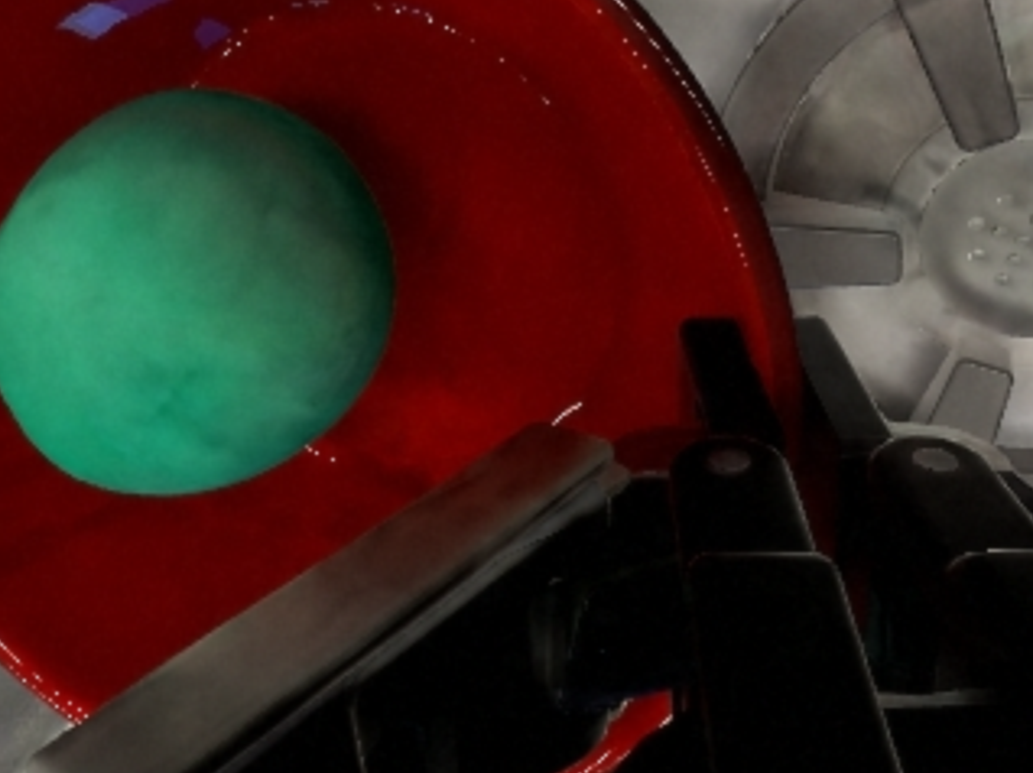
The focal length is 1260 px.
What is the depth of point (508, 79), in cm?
20.2
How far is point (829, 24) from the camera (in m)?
0.247
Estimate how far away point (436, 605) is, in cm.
10.3
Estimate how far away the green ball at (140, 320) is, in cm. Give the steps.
Real size ≈ 6.3 cm
Opposite edges: (5, 405), (366, 179)
Apparent size = sqrt((366 - 5)^2 + (405 - 179)^2) = 426 px
Distance from the camera = focal length * real size / apparent size = 1260 * 6.3 / 426 = 18.6 cm
